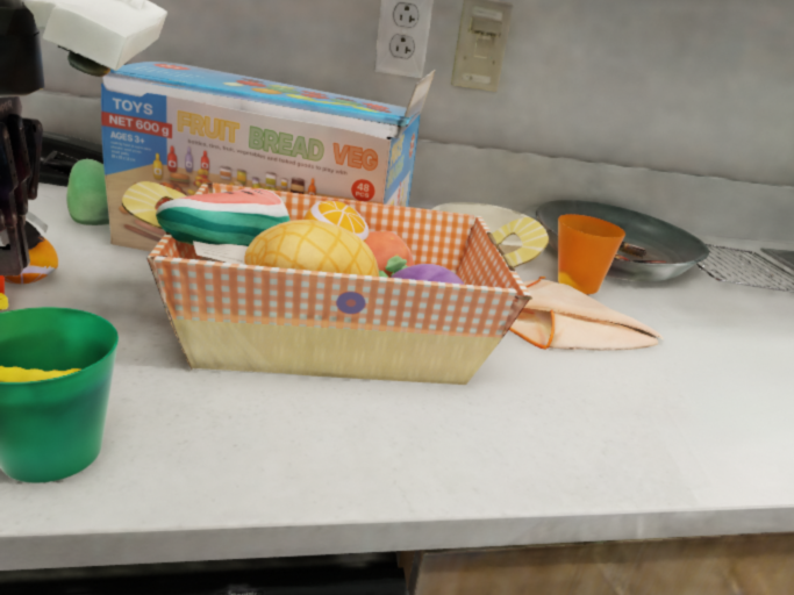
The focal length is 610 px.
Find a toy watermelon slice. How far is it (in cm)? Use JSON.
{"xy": [197, 221], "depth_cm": 44.3}
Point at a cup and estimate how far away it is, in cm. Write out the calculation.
Pixel: (595, 250)
Edge pixels: (558, 241), (611, 264)
Apparent span = √((611 − 558)² + (264 − 241)²) = 58 px
Actual span ≈ 6.7 cm
Depth = focal length × actual span ÷ apparent span = 610 × 6.7 ÷ 58 = 70.5 cm
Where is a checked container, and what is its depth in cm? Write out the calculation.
Pixel: (441, 338)
Edge pixels: (153, 275), (531, 296)
Apparent span = √((531 − 153)² + (296 − 275)²) = 379 px
Actual span ≈ 26.6 cm
Depth = focal length × actual span ÷ apparent span = 610 × 26.6 ÷ 379 = 42.8 cm
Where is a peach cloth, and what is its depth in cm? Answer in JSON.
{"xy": [556, 313], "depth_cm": 63.5}
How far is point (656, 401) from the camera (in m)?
0.55
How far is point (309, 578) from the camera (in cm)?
39.8
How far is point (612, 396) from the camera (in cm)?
54.1
